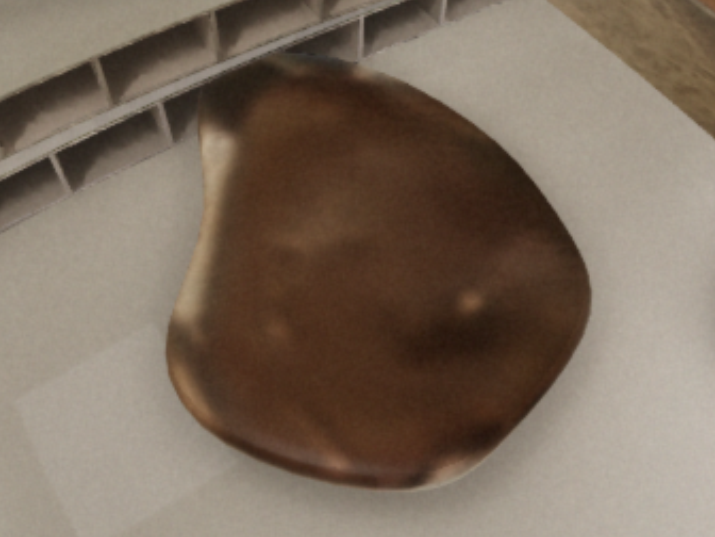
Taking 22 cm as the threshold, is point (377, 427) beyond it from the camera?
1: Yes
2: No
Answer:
2
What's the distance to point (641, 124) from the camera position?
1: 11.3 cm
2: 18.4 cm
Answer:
2
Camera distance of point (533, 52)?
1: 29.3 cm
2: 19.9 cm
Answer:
2
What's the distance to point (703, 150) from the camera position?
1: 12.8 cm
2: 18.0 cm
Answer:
2
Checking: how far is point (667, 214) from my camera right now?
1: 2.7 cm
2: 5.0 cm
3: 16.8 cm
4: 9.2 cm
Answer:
3
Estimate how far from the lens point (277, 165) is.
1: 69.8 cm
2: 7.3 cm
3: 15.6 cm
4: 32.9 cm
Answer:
3
